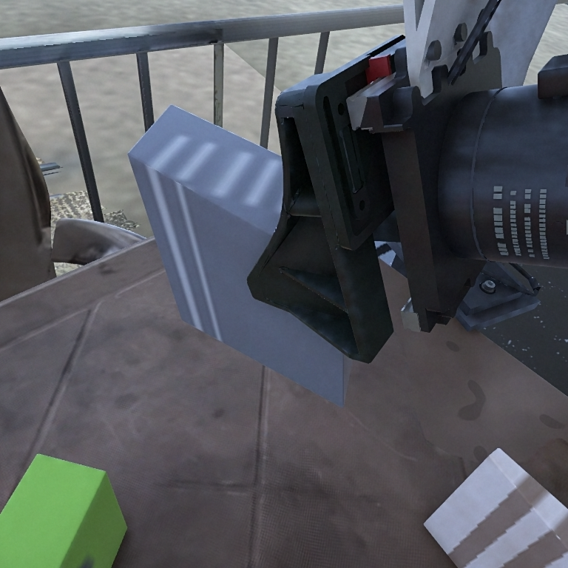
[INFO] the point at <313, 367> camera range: 9.8 in.
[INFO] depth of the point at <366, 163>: 6.0 in.
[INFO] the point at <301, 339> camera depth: 9.4 in.
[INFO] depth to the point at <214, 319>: 11.2 in.
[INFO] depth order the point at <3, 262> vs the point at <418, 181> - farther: The point at <3, 262>.
